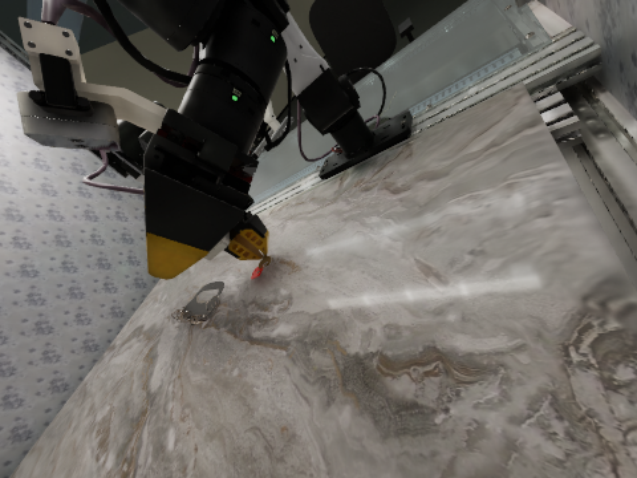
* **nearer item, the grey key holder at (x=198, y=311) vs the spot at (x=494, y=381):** The spot at (x=494, y=381)
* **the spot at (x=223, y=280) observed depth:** 540 mm
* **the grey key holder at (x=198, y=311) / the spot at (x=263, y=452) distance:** 343 mm
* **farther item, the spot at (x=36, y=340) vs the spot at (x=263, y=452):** The spot at (x=36, y=340)
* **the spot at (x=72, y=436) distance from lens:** 529 mm
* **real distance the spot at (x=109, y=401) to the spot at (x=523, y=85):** 873 mm
